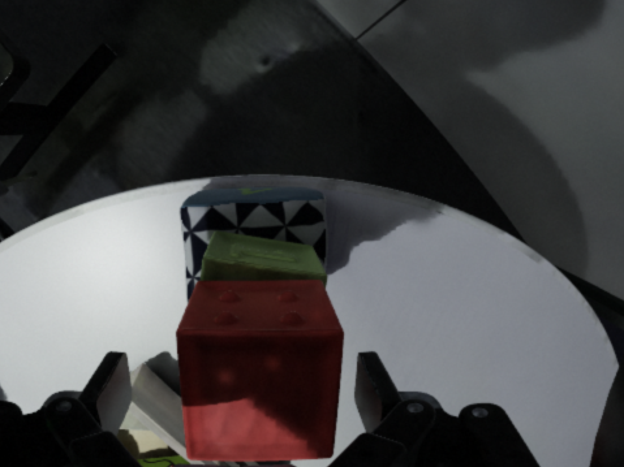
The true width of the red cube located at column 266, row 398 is 5.3cm.
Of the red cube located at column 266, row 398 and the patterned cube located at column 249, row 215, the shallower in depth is the red cube.
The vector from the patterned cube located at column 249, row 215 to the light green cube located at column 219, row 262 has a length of 5.5cm.
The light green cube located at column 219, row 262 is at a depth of 19.1cm.
